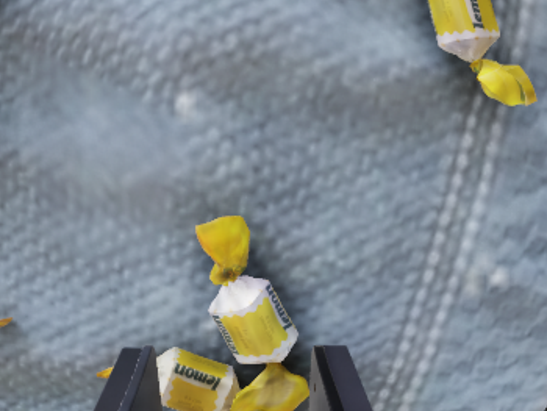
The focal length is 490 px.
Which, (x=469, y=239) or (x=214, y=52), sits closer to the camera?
(x=214, y=52)

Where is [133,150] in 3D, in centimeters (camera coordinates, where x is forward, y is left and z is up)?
(11.4, 3.4, 1.4)

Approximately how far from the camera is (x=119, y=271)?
123mm

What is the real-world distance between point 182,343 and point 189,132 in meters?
0.06

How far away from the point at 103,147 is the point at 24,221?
32 millimetres

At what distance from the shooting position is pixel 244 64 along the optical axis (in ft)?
0.36

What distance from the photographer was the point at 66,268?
0.12m

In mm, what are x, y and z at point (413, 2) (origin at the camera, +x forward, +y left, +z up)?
(112, -35, 51)

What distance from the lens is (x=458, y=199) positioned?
127 millimetres

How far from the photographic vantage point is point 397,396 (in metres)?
0.14

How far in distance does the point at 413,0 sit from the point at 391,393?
0.366ft

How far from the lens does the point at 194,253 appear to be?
0.12m

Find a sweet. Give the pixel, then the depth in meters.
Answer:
(471,24), 0.100 meters

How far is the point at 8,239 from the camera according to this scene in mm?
121

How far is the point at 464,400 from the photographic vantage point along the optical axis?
0.463 ft

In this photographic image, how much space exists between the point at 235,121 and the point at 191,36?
22mm
